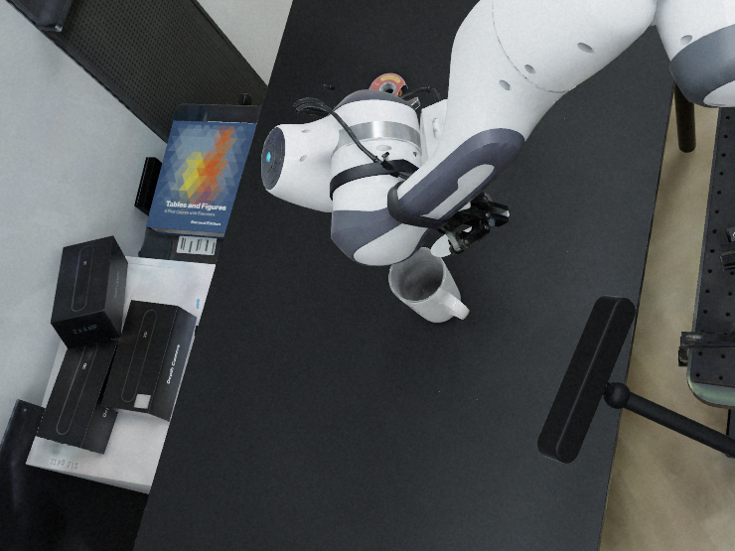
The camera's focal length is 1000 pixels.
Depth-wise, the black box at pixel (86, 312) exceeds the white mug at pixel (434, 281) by 0.27m.
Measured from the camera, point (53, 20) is 1.79m away.
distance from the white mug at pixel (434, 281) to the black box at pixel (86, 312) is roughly 0.66m
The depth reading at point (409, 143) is 1.03m.
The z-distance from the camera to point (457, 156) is 0.89m.
